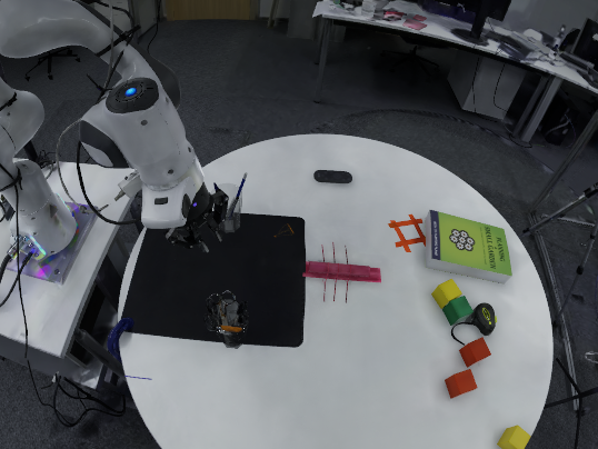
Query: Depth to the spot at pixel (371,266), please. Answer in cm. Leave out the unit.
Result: 92.2
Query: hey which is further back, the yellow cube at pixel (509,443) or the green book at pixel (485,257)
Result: green book
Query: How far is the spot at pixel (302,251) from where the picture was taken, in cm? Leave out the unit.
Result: 93.0
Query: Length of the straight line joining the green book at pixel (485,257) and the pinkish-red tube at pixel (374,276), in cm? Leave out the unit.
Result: 33.1
